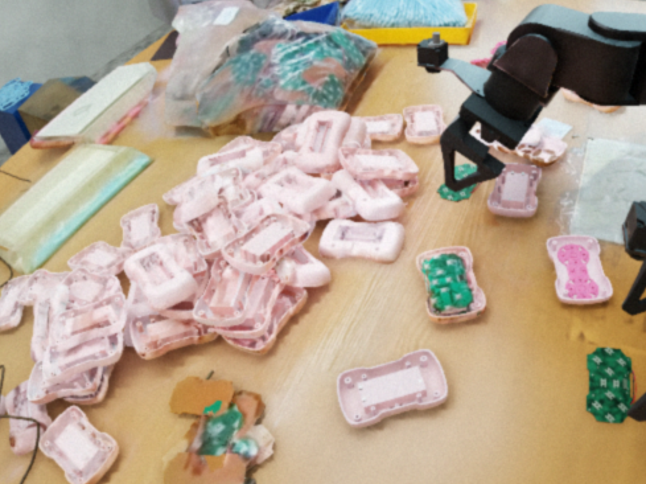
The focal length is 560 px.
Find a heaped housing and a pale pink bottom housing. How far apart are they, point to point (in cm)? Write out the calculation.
Heaped housing: at (90, 351), depth ≈ 49.2 cm
Pale pink bottom housing: at (424, 370), depth ≈ 46.7 cm
Difference across the image ≈ 31.8 cm
Depth difference = 49.2 - 46.7 = 2.5 cm
Distance = √(difference across the image² + depth difference²) = √(31.8² + 2.5²) = 31.9 cm
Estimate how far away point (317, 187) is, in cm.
59.5
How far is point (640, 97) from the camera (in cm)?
43.6
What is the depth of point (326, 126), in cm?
65.3
